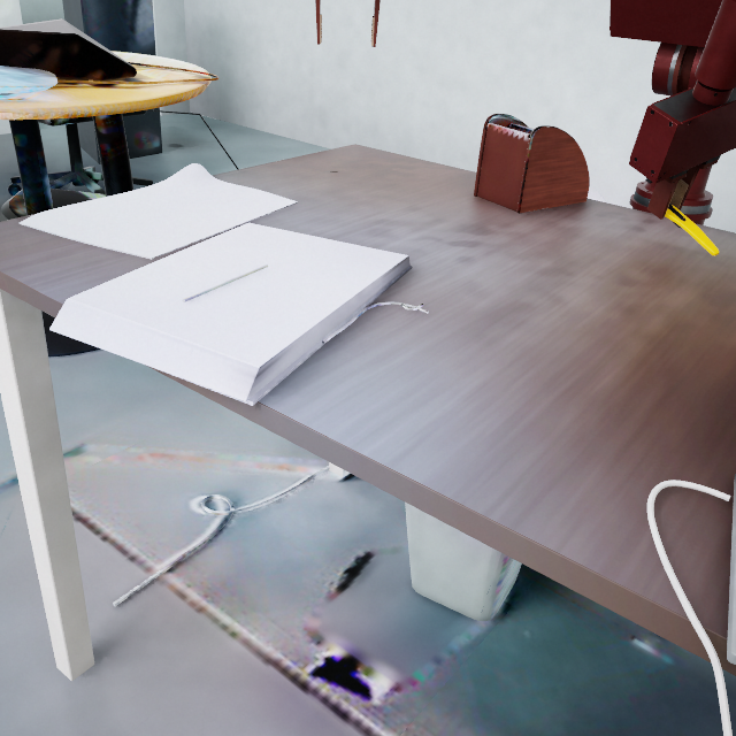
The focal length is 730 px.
the yellow utility knife @ column 710, row 247 depth from viewpoint: 33.4 inches
camera range to point column 222, row 192: 42.4 inches
the brown compartment box @ column 541, row 171 camera depth: 42.2 inches
